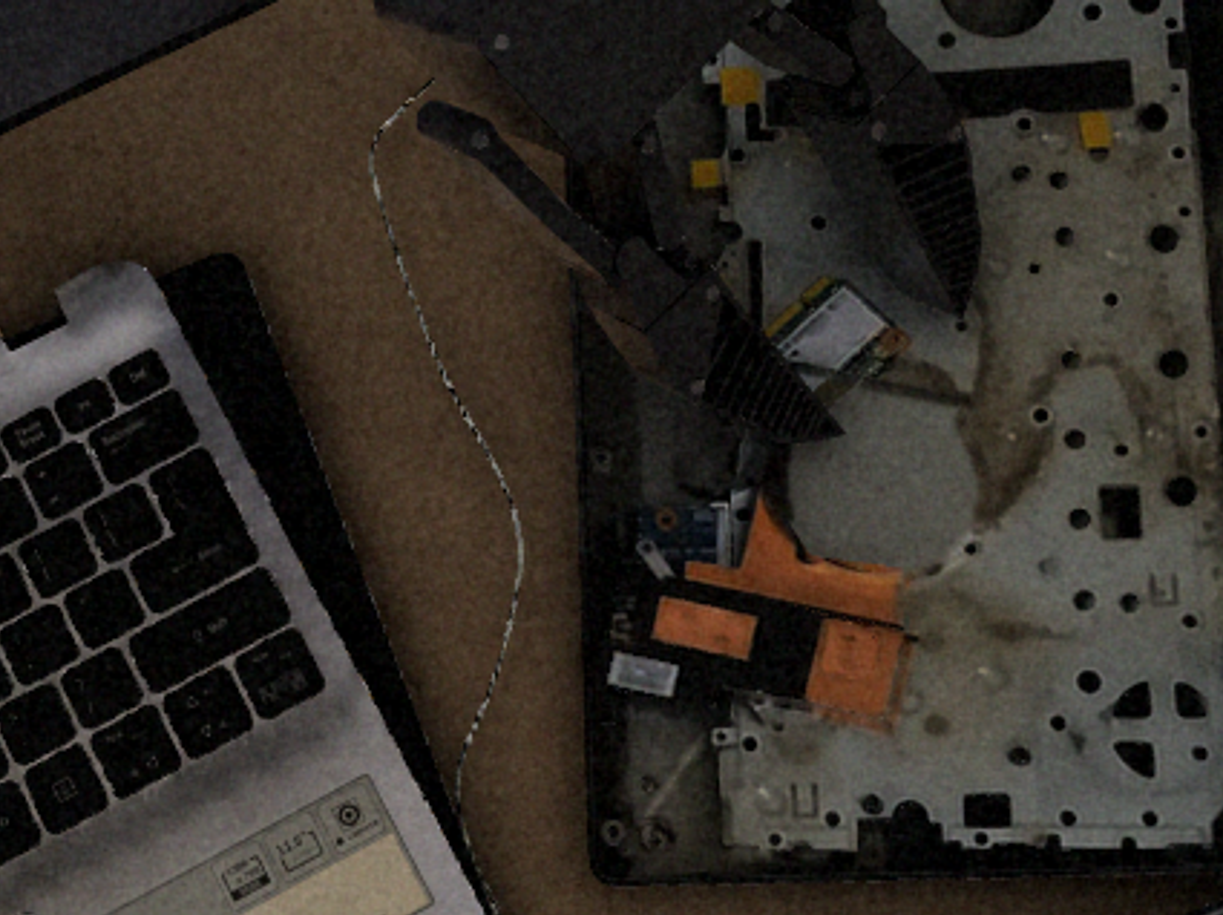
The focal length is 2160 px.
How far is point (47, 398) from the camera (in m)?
0.562
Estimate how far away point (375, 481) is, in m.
0.557
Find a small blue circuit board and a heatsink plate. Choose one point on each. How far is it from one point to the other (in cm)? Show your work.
Small blue circuit board: pixel (674, 545), depth ≈ 53.8 cm
Heatsink plate: pixel (775, 588), depth ≈ 52.9 cm
Offset in the image plane ≈ 2.6 cm
Depth offset = 53.8 - 52.9 = 0.9 cm
Total distance = √(offset in the image plane² + depth offset²) = √(2.6² + 0.9²) = 2.8 cm
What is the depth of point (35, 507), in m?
0.555
